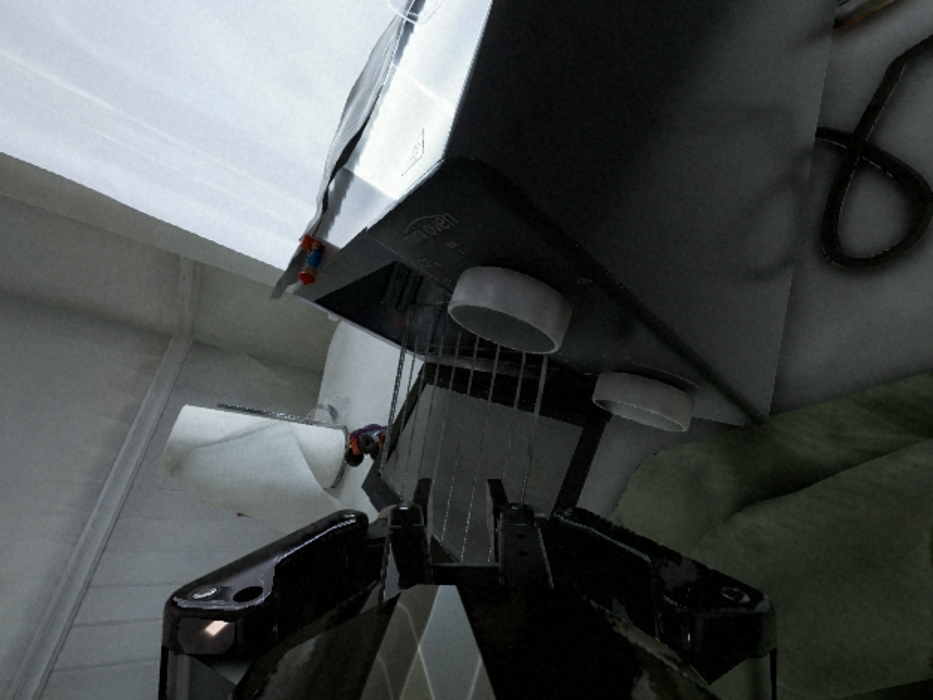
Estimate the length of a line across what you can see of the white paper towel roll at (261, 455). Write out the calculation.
Real size ≈ 16.4 cm
Edges: (252, 517), (268, 418)
Size in the image = √((268 − 252)² + (517 − 418)²) = 100 px
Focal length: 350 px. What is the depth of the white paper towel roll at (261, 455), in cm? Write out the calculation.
Depth = focal length × real size ÷ size in the image = 350 × 16.4 ÷ 100 = 57.4 cm
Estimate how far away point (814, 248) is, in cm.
18.0
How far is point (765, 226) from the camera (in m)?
0.151
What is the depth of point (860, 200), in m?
0.170
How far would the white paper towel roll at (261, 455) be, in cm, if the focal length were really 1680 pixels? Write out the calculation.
Depth = focal length × real size ÷ size in the image = 1680 × 16.4 ÷ 100 = 275.5 cm
